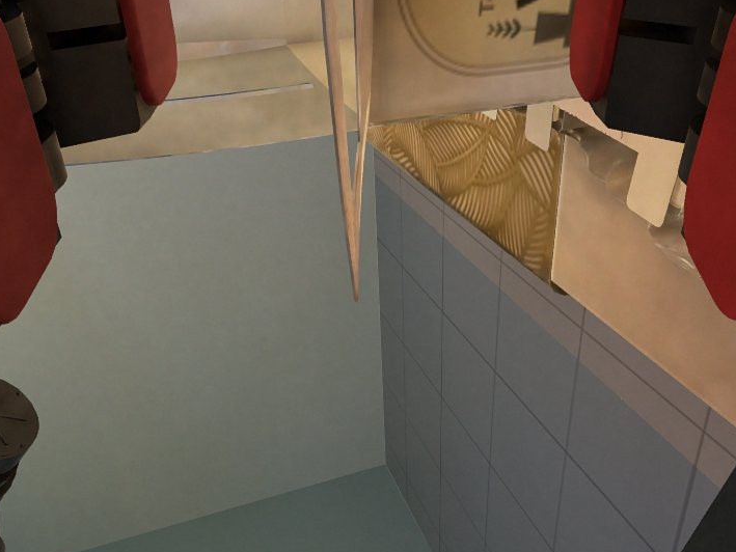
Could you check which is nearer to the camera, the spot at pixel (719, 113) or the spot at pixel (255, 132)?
The spot at pixel (719, 113)

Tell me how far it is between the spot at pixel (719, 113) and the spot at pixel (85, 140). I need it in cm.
10.6 centimeters

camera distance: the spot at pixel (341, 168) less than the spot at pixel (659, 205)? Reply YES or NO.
YES

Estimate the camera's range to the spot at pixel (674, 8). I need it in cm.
11.5 centimeters

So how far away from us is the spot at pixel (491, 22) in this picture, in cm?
20.3 centimeters

